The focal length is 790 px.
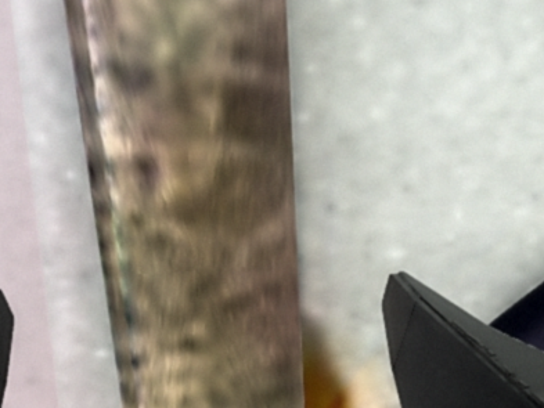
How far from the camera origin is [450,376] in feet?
0.383

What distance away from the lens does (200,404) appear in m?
0.212

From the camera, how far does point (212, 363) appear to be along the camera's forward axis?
20.7cm

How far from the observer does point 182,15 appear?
17.5cm

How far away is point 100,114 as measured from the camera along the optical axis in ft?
0.595

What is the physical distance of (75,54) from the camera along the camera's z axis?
0.582 feet

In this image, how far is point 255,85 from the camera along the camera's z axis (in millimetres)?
182

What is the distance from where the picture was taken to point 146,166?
18.7cm

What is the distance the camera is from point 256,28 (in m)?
0.177

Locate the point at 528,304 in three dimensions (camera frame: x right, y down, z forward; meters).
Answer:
(0.079, 0.032, 0.253)

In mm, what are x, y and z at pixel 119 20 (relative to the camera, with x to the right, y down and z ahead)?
(-34, -41, 174)

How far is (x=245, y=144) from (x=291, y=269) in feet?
0.116

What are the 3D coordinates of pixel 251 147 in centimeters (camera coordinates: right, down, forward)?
(-0.5, -1.3, 18.7)

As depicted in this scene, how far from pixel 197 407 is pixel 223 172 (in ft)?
0.221

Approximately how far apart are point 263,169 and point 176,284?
0.122 ft

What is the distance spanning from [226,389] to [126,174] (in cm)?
6.5

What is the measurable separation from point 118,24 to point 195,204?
0.152ft
